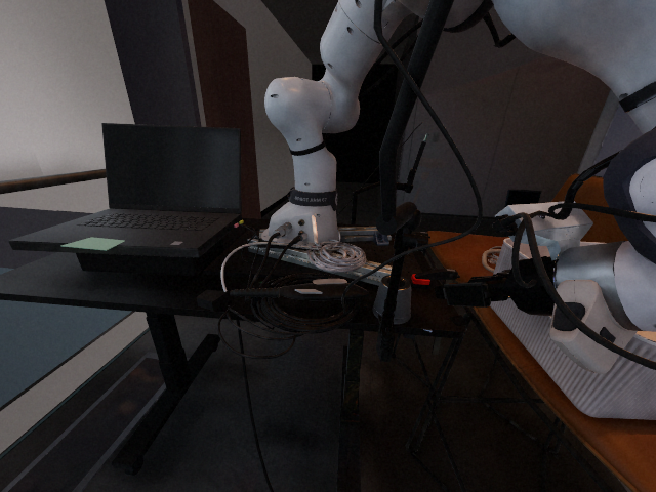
> Where along the depth axis is the black laptop seen at 165,216, counting from the camera? Round it. Tell me briefly.
Around 71 centimeters.
> is the surface at 485,264 behind the surface at 487,2 depth-wise
Answer yes or no.
yes
> Please report the distance between the lens and the surface at 216,134. Round it. Tell me briefly.
That's 72 centimeters.
> I want to know how far the black laptop seen at 165,216 is from the surface at 508,12. Round it. Tell me briefly.
Around 79 centimeters, point to point.
> Compare the depth of the surface at 508,12 and the surface at 318,158. Which is farther? Tell me briefly.
Farther: the surface at 318,158
> If I'm looking through this camera, how far away is the surface at 221,168? Round it. Tell me briefly.
Its depth is about 74 centimeters.
> How far into the scene is the surface at 17,276, counting from the camera? Round it. Tell me briefly.
About 61 centimeters.
